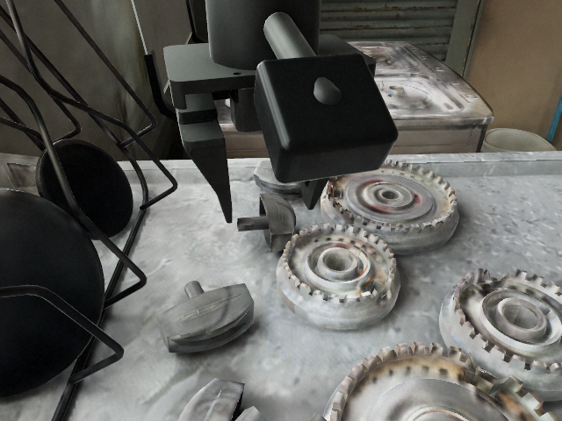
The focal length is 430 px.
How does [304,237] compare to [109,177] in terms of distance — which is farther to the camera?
[109,177]

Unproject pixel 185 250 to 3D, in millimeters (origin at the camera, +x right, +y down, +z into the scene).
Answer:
(-62, 26, 280)

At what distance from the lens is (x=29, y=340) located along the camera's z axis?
0.193m

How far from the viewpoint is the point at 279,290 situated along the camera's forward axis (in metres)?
0.242

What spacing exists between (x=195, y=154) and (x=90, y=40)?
5.25 inches

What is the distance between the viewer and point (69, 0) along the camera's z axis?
1.644 ft

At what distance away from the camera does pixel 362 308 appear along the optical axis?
0.223 metres

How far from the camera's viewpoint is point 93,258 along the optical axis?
0.198m

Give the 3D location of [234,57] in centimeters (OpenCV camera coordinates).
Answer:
(-2.2, -7.2, 20.1)

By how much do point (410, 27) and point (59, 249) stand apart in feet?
5.258

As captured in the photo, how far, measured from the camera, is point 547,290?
0.226 m

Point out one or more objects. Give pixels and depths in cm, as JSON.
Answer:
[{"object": "black wire rack", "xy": [42, 292], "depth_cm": 16.1}, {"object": "grey knob", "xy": [271, 217], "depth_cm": 27.0}]

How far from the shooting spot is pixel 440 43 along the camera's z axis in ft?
5.176

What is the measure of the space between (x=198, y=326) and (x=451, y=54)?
1670mm

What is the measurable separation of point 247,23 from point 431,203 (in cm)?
17.8

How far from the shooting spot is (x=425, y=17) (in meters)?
1.518

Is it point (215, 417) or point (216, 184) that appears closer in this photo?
point (215, 417)

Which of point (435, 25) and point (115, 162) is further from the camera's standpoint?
point (435, 25)
